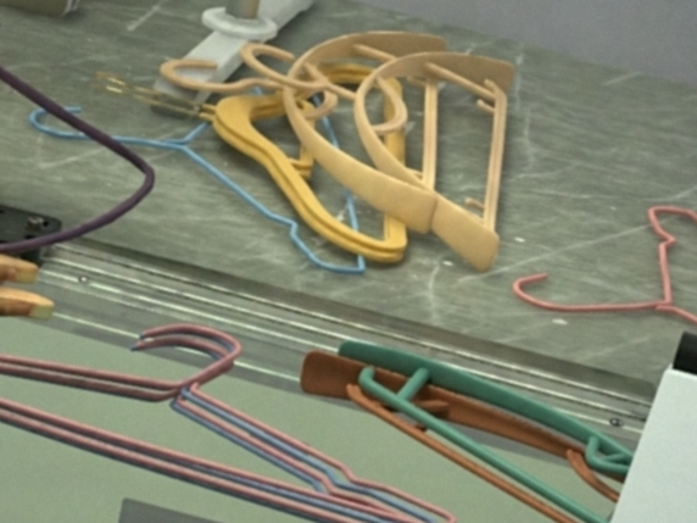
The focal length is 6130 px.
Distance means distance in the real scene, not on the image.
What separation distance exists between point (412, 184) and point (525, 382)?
0.264 m

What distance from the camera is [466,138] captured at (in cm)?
437.4

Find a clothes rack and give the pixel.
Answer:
(260, 1)

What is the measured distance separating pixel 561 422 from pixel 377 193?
42.5cm

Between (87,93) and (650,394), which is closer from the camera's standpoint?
(650,394)

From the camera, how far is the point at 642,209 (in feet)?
14.099

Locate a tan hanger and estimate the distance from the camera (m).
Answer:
(405, 206), 4.114 m

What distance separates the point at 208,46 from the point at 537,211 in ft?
0.975

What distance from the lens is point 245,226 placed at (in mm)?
4086

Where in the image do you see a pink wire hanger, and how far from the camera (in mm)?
(332, 517), 3566 mm

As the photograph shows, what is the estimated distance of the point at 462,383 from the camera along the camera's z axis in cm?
378.2

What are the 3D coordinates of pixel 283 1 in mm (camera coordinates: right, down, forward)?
(-48, -192, 4535)

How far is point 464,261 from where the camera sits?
4.106 metres

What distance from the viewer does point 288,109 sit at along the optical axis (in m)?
4.255

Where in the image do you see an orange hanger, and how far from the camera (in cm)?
[343, 378], 378.8 cm

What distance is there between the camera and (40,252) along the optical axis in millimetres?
3910

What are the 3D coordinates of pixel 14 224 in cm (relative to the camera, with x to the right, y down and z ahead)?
(-21.5, -2.3, 393.6)

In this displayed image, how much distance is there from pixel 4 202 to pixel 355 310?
248 mm

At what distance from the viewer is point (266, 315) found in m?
3.922

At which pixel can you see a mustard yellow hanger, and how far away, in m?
(234,115), 4.237 m

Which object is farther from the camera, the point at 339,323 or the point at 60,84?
the point at 60,84
